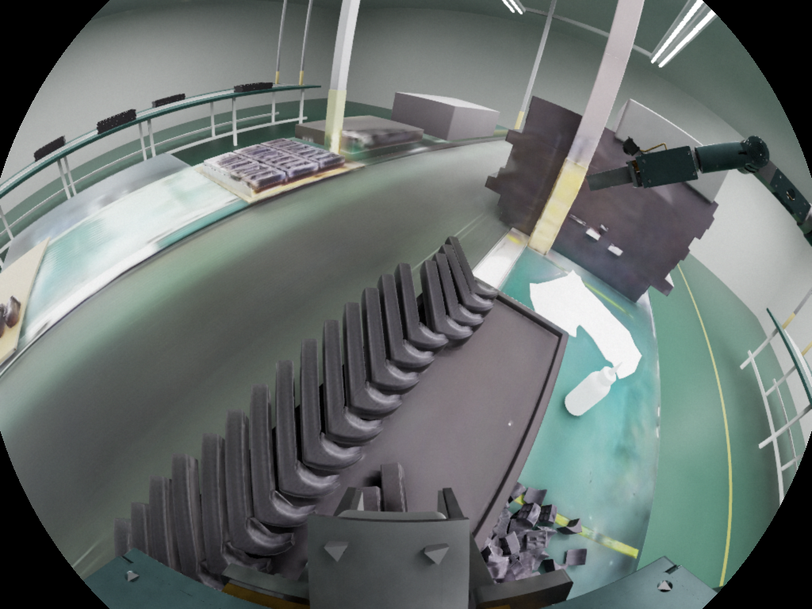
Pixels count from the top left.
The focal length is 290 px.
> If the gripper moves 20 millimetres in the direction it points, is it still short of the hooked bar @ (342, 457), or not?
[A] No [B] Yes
B
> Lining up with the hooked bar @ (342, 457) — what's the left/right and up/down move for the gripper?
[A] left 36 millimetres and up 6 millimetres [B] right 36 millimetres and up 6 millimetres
A
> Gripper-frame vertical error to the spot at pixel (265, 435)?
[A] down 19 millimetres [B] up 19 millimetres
B
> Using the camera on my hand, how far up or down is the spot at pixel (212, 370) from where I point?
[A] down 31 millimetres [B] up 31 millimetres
B
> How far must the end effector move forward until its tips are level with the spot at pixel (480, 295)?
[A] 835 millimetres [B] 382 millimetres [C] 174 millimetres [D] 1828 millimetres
C
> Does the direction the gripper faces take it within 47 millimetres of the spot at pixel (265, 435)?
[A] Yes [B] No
B
